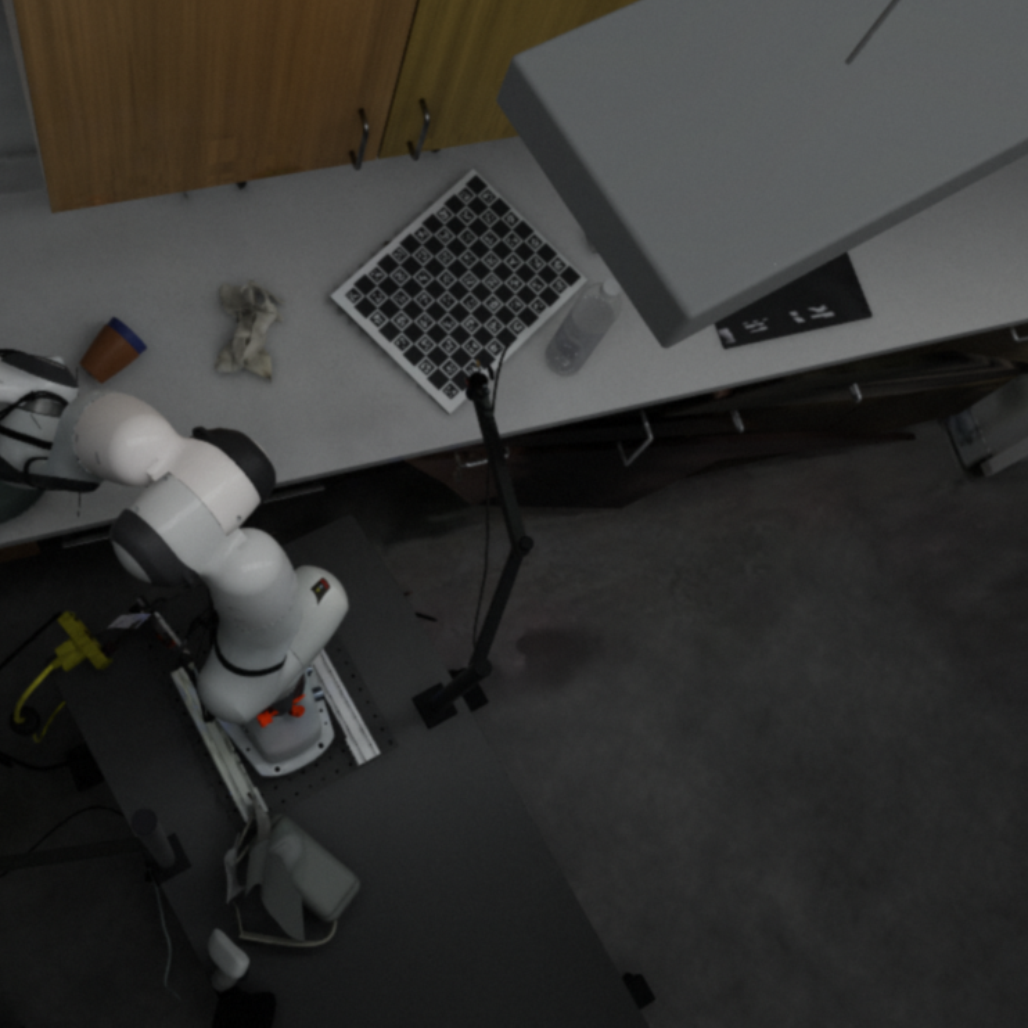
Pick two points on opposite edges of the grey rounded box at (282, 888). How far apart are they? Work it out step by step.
Physical span ≈ 20.8 cm
Opposite edges: (226, 853), (336, 923)
Span in the image = √((336 − 226)² + (923 − 853)²) = 130 px
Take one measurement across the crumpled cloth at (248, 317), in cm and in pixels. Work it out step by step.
Physical span ≈ 15.6 cm
Opposite edges: (239, 369), (255, 282)
Span in the image = √((255 − 239)² + (369 − 282)²) = 88 px
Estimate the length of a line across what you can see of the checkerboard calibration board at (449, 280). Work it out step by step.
Physical span ≈ 29.6 cm
Opposite edges: (401, 232), (517, 348)
Span in the image = √((517 − 401)² + (348 − 232)²) = 164 px
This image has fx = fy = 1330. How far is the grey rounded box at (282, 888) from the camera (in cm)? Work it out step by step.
Depth = focal length × physical span ÷ span in the image = 1330 × 20.8 ÷ 130 = 212.8 cm
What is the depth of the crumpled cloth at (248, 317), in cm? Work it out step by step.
Depth = focal length × physical span ÷ span in the image = 1330 × 15.6 ÷ 88 = 235.8 cm
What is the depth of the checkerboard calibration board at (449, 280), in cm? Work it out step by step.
Depth = focal length × physical span ÷ span in the image = 1330 × 29.6 ÷ 164 = 240.0 cm
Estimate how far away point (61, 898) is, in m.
2.800
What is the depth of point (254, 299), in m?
2.279
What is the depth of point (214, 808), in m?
2.146
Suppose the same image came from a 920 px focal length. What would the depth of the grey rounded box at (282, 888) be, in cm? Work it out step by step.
Depth = focal length × physical span ÷ span in the image = 920 × 20.8 ÷ 130 = 147.2 cm
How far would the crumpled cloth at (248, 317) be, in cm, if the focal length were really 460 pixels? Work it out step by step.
Depth = focal length × physical span ÷ span in the image = 460 × 15.6 ÷ 88 = 81.5 cm
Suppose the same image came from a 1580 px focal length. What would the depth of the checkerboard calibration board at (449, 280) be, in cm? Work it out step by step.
Depth = focal length × physical span ÷ span in the image = 1580 × 29.6 ÷ 164 = 285.2 cm
